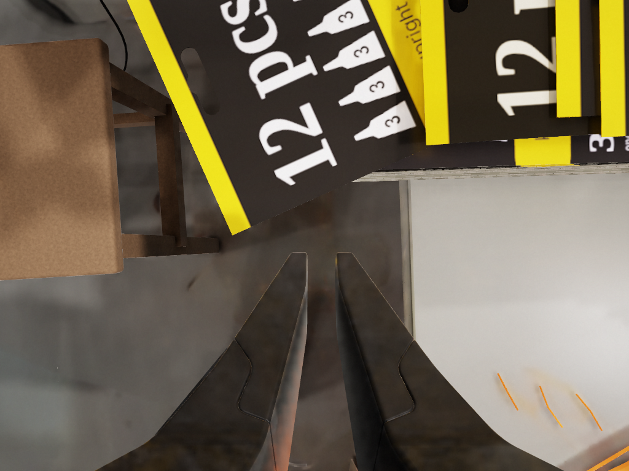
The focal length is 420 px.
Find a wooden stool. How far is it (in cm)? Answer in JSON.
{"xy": [38, 194], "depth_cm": 53.5}
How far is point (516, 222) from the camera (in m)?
0.196
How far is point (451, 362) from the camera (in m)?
0.197
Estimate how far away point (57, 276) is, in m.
0.539
